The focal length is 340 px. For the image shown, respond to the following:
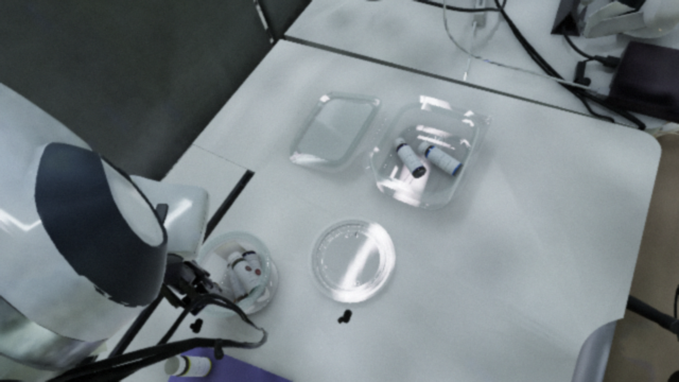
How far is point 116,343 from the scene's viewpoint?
0.531 m

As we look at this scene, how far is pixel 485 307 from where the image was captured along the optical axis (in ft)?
1.513

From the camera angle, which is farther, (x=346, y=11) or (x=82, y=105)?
(x=346, y=11)

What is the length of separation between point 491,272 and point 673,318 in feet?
0.764

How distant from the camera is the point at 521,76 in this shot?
0.633 metres

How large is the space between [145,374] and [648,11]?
996mm

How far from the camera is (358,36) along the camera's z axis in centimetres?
76.9

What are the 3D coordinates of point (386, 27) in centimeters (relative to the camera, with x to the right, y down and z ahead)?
(10.7, -37.1, 76.6)

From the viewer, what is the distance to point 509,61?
25.82 inches

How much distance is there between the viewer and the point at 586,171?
525 millimetres

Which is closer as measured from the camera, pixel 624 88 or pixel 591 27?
pixel 624 88

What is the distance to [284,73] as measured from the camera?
75.4 cm

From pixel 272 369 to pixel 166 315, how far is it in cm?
19.9

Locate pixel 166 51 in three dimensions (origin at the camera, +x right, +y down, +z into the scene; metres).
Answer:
(-0.315, -0.253, 0.616)

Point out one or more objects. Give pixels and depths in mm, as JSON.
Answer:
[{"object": "round plastic lid", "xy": [359, 271], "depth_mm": 513}, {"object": "translucent rectangular plasticware", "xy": [334, 124], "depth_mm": 632}, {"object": "yellow banded white vial", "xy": [192, 368], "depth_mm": 443}, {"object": "dark rectangular box", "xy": [653, 73], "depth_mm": 554}]

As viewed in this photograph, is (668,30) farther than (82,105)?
Yes

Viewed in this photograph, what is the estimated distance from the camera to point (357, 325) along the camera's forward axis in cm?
48.0

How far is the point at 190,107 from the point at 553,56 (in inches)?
28.43
